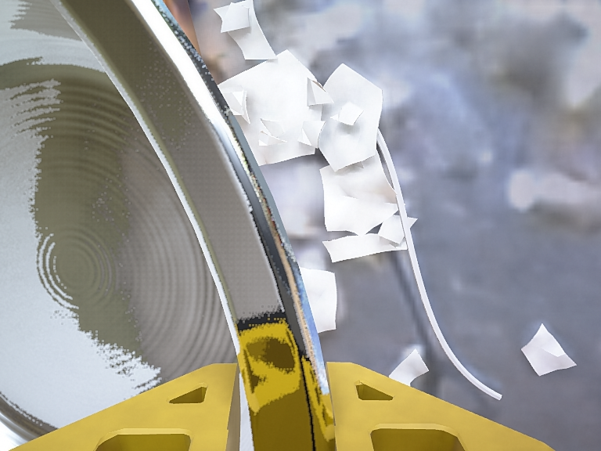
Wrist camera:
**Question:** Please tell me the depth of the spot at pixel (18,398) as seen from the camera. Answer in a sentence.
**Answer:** From the viewpoint of this photo, the spot at pixel (18,398) is 19.1 cm away.

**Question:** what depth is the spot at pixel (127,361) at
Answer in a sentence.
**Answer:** Relative to the camera, the spot at pixel (127,361) sits at a depth of 17.5 cm.

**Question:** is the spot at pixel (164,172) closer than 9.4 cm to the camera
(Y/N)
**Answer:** N

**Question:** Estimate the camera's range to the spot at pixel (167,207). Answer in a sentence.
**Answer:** The scene depth at the spot at pixel (167,207) is 16.0 cm.

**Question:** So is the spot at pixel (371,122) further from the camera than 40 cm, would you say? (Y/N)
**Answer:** N

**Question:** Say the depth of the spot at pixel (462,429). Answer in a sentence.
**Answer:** The distance between the lens and the spot at pixel (462,429) is 7.2 cm.

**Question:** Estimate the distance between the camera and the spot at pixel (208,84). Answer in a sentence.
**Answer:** As far as I can tell, the spot at pixel (208,84) is 6.4 cm from the camera.

